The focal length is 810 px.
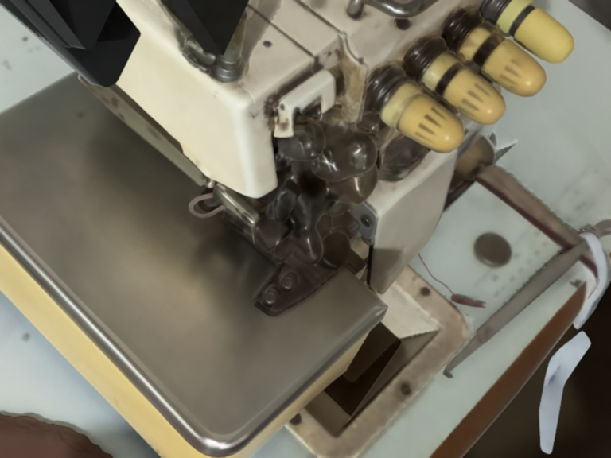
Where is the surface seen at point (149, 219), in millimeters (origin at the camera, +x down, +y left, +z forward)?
(-4, 76, 393)

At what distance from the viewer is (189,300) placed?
1.225 ft

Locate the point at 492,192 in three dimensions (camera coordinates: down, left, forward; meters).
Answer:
(-0.025, -0.129, 0.552)

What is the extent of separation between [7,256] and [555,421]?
33.7cm

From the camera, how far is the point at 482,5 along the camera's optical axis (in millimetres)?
403

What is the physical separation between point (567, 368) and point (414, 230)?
14.3cm

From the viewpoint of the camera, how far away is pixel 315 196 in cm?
38.3

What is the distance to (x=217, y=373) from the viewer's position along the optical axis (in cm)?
35.6

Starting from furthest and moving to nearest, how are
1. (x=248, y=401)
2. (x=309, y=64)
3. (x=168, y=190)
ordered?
1. (x=168, y=190)
2. (x=248, y=401)
3. (x=309, y=64)

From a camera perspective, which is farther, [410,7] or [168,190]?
[168,190]

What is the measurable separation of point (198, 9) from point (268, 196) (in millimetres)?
192

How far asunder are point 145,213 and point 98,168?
3.5cm

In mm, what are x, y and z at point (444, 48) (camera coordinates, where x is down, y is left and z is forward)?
(-82, -63, 366)

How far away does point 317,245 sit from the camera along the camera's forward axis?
15.32 inches

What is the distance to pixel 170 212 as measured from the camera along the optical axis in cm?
39.8

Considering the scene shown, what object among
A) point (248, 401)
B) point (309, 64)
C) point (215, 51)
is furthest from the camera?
point (248, 401)

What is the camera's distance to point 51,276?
36.8 centimetres

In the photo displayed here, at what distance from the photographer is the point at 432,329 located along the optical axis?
0.499 meters

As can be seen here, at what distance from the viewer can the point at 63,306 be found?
367mm

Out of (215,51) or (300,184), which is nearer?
(215,51)

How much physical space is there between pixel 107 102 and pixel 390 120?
14.0cm

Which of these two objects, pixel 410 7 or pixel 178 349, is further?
pixel 178 349

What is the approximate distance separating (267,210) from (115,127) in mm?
105
